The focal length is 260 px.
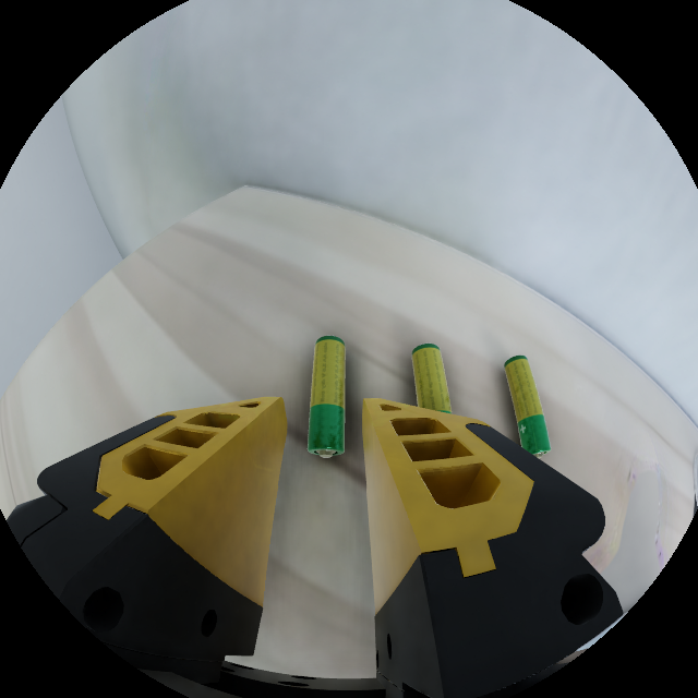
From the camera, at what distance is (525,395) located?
0.327 ft

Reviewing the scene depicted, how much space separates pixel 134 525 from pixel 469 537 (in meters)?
0.036

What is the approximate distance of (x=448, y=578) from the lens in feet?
0.053

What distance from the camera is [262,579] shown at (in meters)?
0.050

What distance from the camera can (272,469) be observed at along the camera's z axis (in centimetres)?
6.8

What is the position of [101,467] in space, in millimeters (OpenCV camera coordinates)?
(-39, 19, 25)

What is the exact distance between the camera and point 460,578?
16 mm

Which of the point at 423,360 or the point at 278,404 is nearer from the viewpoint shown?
the point at 278,404

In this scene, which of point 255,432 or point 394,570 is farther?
point 255,432

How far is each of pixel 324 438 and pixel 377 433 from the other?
0.042 metres

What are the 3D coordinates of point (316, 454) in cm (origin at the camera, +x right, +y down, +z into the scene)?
(-1.2, 4.0, 9.4)

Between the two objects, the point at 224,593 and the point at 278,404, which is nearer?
the point at 224,593

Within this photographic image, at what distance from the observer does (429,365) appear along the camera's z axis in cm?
10.6

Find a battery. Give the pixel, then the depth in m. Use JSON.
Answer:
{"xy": [331, 442], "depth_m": 0.087}

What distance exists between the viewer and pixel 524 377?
104 mm

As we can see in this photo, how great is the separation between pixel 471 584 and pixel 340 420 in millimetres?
80

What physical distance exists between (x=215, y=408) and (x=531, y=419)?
11.9 centimetres

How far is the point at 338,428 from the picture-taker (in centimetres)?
9.1
